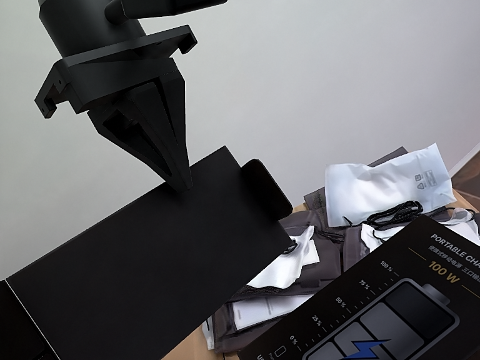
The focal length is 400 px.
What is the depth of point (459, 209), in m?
0.578
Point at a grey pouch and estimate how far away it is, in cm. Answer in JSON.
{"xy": [227, 310], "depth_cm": 62.9}
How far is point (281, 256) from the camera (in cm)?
63.3
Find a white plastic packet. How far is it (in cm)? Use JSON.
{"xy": [392, 185], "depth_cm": 65.5}
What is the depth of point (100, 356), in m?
0.246
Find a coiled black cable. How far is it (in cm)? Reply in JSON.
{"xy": [400, 206], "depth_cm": 63.3}
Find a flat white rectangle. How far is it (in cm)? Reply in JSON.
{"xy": [268, 306], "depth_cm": 60.6}
